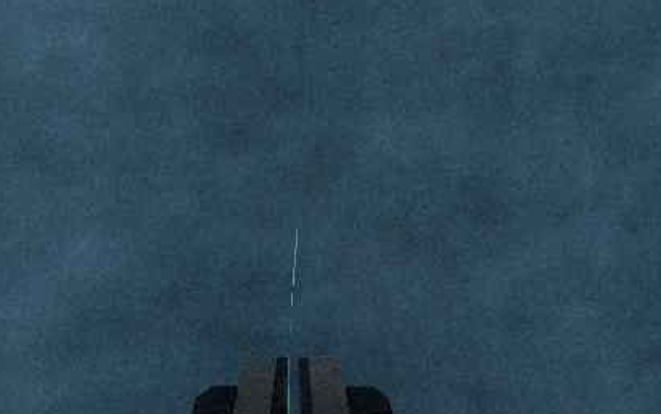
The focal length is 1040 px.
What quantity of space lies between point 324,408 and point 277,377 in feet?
0.045

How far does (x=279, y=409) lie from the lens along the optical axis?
144mm

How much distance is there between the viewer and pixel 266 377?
15.6 cm

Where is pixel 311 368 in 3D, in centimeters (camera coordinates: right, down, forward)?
(-0.3, 2.4, 16.0)

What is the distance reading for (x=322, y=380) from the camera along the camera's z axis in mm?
155

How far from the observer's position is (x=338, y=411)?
143mm

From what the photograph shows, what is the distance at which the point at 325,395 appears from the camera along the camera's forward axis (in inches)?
5.87

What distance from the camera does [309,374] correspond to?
6.20 inches

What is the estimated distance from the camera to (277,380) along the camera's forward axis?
15.5 cm

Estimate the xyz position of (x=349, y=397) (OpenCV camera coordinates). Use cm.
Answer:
(0.3, 2.9, 16.0)

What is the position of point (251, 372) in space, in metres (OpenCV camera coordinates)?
(-0.012, 0.025, 0.158)

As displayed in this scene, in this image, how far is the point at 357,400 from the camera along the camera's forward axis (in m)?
0.158

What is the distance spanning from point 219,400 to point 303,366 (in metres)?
0.014

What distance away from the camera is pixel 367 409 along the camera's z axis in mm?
155
